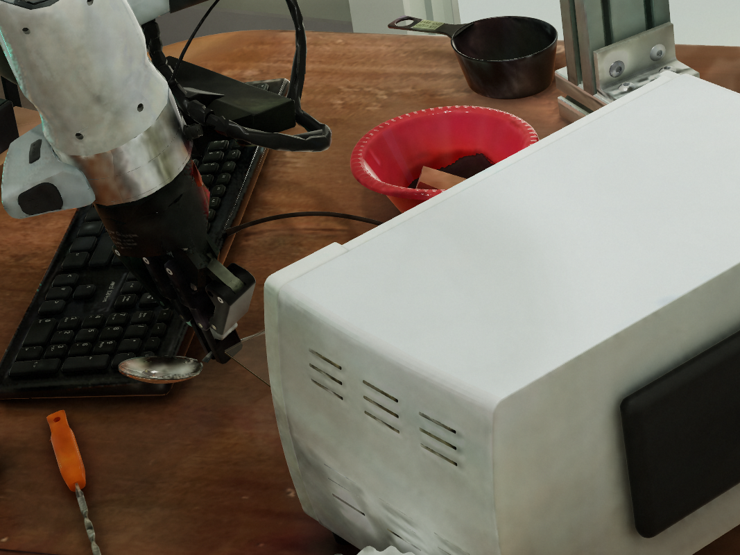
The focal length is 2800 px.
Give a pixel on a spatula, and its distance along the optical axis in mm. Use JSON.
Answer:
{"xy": [64, 432], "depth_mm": 1961}

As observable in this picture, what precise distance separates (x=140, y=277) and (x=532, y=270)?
385 mm

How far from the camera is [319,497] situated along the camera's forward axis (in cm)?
178.3

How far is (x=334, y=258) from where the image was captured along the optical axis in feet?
5.713

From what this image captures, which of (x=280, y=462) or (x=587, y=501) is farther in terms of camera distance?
(x=280, y=462)

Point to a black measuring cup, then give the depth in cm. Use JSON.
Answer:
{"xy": [521, 53], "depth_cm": 237.6}

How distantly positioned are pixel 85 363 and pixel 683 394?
53.6 centimetres

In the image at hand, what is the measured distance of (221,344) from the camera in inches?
77.98

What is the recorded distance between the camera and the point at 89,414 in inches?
78.74

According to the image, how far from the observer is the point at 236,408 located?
1.980 m

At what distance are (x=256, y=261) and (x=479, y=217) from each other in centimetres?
43.0

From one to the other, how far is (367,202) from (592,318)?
23.49 inches

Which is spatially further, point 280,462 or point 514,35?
point 514,35

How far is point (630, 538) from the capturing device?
1687mm

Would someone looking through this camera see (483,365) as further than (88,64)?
No

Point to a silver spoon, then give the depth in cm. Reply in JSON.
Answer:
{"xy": [134, 368], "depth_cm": 196.9}

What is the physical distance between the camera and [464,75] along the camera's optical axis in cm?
235.0

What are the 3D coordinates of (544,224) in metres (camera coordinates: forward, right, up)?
(1.737, 0.109, 0.033)

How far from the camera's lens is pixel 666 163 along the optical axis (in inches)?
70.08

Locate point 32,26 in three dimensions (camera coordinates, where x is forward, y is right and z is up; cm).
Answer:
(176.1, -21.3, 15.8)
